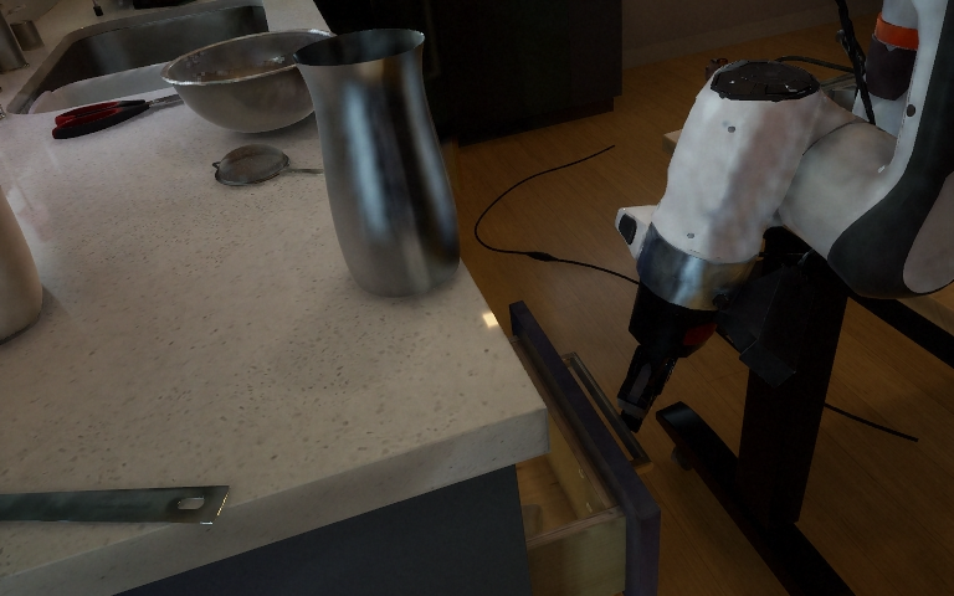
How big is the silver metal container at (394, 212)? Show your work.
Physical span: about 17.5 cm
Edge pixels: (355, 32), (404, 296)
Apparent span = sqrt((404 - 355)^2 + (296 - 32)^2) = 269 px
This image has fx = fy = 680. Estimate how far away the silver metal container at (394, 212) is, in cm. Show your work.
Depth = focal length * physical span / apparent span = 680 * 17.5 / 269 = 44.2 cm
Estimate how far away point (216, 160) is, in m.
0.72
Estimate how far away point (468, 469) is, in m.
0.37
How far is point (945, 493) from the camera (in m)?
1.32
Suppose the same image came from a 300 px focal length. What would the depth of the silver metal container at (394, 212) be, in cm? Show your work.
Depth = focal length * physical span / apparent span = 300 * 17.5 / 269 = 19.5 cm
